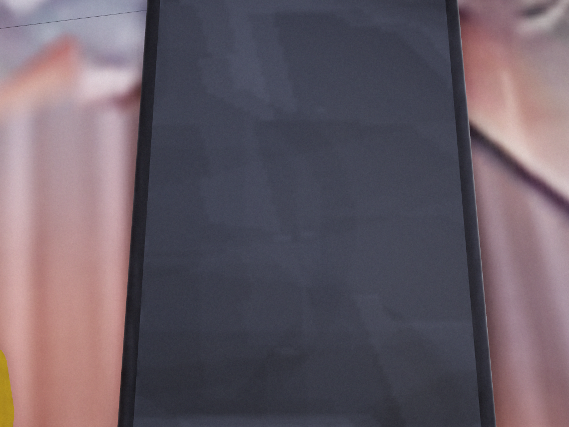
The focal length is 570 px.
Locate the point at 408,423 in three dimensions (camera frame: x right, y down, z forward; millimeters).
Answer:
(22, 38, 103)

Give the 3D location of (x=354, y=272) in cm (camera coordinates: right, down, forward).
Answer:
(1.4, 1.1, 11.0)

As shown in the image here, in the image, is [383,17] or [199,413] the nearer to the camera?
[199,413]

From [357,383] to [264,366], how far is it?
0.018 m

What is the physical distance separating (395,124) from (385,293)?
35mm

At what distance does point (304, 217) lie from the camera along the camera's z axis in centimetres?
11.3

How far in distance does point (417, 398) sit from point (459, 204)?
1.51 inches

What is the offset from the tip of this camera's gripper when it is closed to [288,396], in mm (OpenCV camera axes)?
(-3, 7, 17)

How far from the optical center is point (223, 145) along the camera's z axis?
11.7cm

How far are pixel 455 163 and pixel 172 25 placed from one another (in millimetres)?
67

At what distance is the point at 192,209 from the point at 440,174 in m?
0.050

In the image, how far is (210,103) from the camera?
11.9 cm

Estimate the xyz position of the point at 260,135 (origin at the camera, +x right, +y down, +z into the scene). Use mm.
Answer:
(-5, -16, 117)

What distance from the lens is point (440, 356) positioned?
106mm

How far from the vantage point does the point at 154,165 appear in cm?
11.6

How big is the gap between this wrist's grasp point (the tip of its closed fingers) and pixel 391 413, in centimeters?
2.5

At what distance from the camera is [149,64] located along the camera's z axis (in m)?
0.122

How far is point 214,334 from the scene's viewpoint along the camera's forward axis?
10.7cm

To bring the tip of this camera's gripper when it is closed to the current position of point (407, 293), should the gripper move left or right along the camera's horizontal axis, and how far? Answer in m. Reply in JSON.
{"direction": "right", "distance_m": 0.020}

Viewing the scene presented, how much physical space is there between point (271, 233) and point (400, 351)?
33 mm

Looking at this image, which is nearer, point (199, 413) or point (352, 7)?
point (199, 413)

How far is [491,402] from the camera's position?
104mm

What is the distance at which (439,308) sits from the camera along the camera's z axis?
10.8cm
